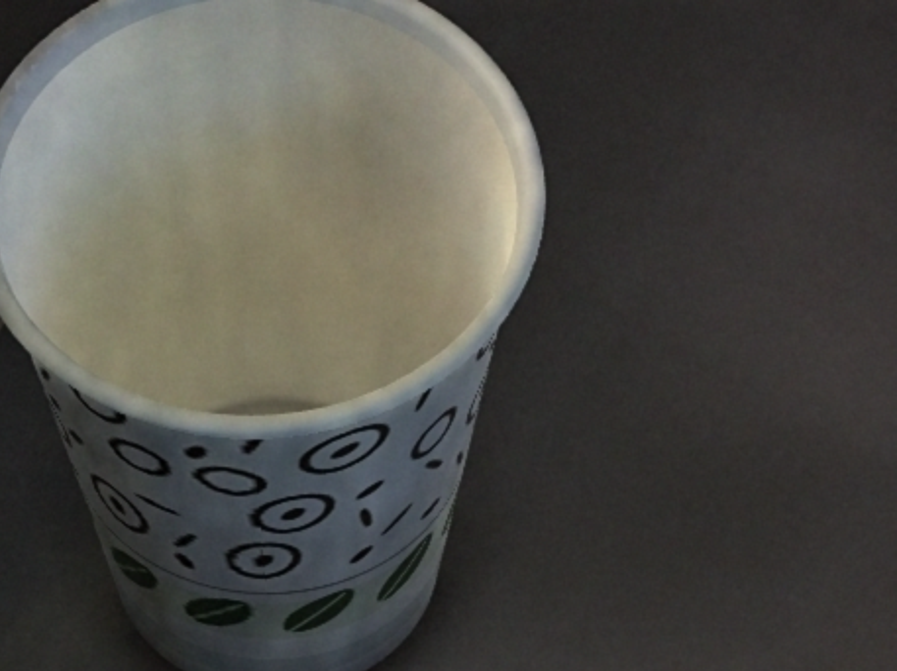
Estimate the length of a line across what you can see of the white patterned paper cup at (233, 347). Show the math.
Real size: about 7.1 cm
Edges: (24, 347), (494, 347)
Size in pixels = 494 - 24 = 470 px
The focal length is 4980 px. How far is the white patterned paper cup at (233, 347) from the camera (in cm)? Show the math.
Depth = focal length * real size / size in pixels = 4980 * 7.1 / 470 = 75.2 cm
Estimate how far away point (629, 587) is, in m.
0.86
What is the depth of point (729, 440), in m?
0.88
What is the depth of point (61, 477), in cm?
88.1
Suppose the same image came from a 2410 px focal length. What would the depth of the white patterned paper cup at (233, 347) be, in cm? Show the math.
Depth = focal length * real size / size in pixels = 2410 * 7.1 / 470 = 36.4 cm
